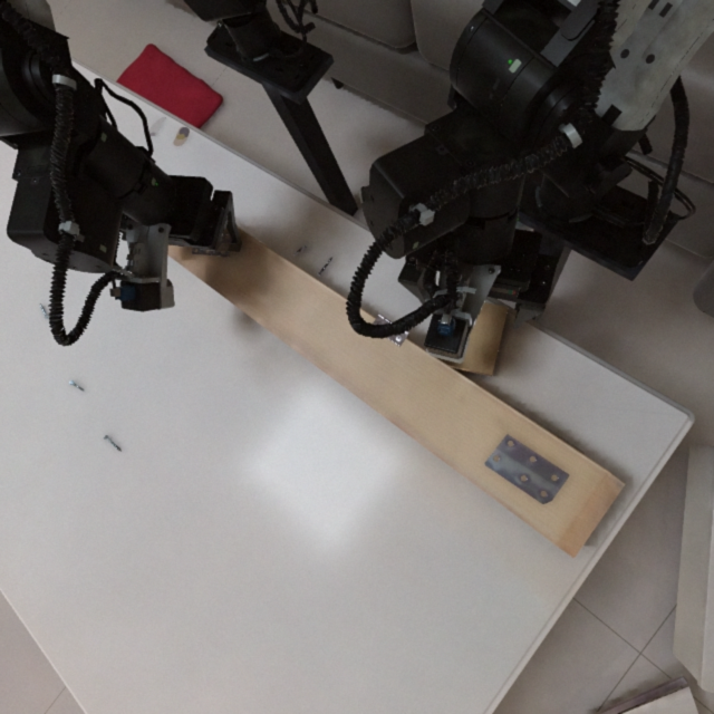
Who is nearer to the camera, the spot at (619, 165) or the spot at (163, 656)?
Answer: the spot at (619, 165)
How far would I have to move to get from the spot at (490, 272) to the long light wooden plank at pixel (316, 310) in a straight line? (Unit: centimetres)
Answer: approx. 19.9 cm
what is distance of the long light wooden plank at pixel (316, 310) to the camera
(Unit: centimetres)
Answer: approx. 49.6 cm
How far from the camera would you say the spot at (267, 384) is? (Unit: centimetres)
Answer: approx. 56.1 cm
